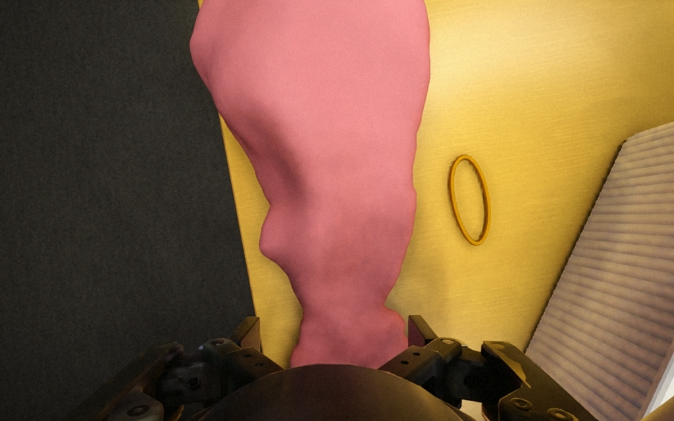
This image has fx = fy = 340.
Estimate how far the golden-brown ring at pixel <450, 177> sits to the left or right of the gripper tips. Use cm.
Right 8.1 cm.
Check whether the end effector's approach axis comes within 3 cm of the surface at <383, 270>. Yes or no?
No.
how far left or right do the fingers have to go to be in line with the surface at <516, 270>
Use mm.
Right 129 mm.
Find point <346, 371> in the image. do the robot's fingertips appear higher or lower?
Higher.
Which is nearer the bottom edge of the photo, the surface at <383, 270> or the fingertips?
The fingertips.
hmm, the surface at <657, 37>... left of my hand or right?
Right.
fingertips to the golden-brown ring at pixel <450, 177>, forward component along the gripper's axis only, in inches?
Approximately 1.5 in.
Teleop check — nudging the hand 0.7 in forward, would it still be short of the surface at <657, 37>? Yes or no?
Yes.
